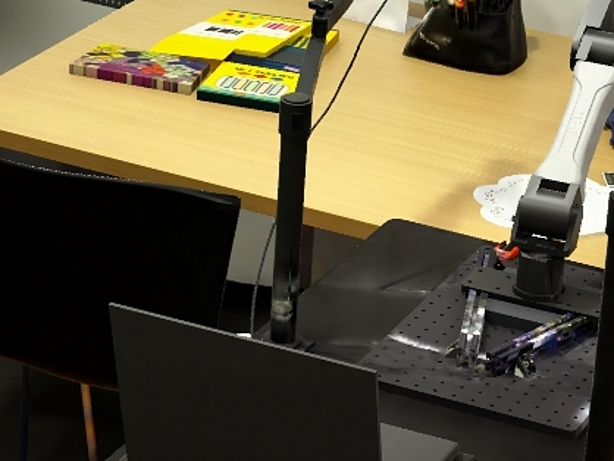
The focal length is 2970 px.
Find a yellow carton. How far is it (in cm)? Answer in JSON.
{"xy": [216, 35], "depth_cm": 496.0}
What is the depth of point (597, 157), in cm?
466.0
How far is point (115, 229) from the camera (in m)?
4.296
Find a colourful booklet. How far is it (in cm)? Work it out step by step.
Position in the image: (171, 71)
Edges: (78, 57), (203, 79)
Span in the image = √((203 - 78)² + (79 - 57)²) = 127 px
Actual span ≈ 21.1 cm
Depth = focal length · actual span / span in the image = 2970 · 21.1 / 127 = 493.4 cm
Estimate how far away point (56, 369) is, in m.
4.469
